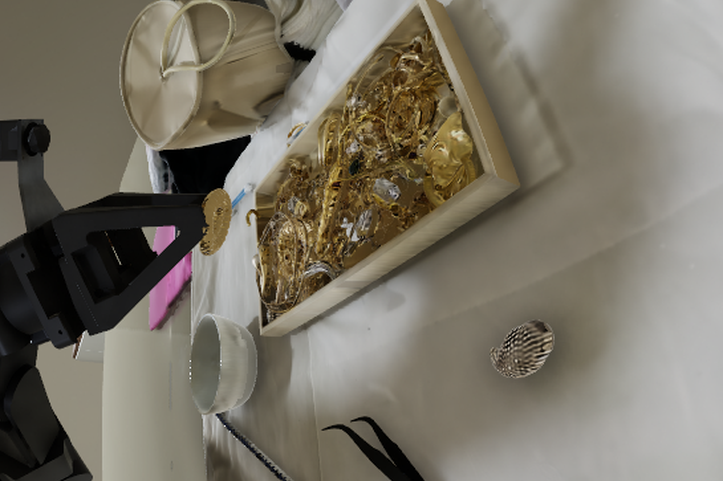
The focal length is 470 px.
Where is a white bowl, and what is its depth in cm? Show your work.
Position in the image: (236, 369)
Endpoints: (223, 317), (223, 412)
Size in pixels = 412 − 317 = 95 px
Actual size ≈ 7.8 cm
Distance = focal length × actual size / size in pixels = 470 × 7.8 / 95 = 38.6 cm
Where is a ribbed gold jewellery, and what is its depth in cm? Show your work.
Position in the image: (218, 225)
Endpoints: (213, 252), (218, 188)
Size in pixels = √((218 − 213)² + (252 − 188)²) = 64 px
Actual size ≈ 3.6 cm
Distance = focal length × actual size / size in pixels = 470 × 3.6 / 64 = 26.4 cm
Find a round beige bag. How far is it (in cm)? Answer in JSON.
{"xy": [212, 45], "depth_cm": 37.9}
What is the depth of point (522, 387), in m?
0.165
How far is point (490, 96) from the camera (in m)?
0.201
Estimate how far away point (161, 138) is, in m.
0.437
